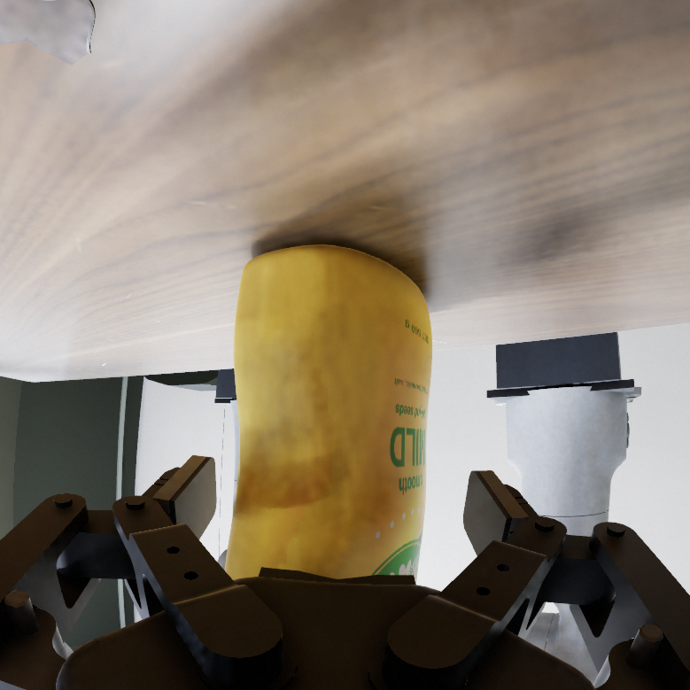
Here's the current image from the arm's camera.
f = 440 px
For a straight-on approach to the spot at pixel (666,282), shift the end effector 13 centimeters right and 7 centimeters up.
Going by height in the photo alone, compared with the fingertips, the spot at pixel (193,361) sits higher.
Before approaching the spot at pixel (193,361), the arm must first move 13 centimeters left and 1 centimeter up.
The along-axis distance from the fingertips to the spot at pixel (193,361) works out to 23 centimeters.
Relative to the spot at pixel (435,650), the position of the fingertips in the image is higher.
